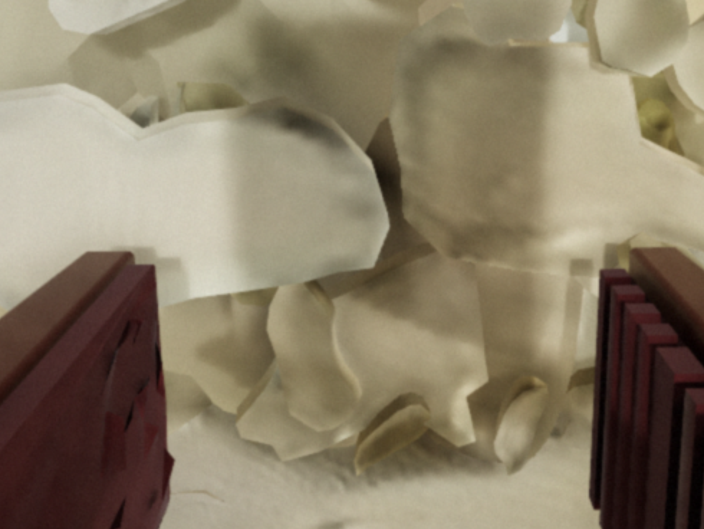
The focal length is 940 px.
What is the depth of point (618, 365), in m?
0.069
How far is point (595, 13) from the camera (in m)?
0.077
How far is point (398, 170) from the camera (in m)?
0.092
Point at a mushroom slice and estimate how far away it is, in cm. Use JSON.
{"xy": [355, 334], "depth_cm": 9.6}
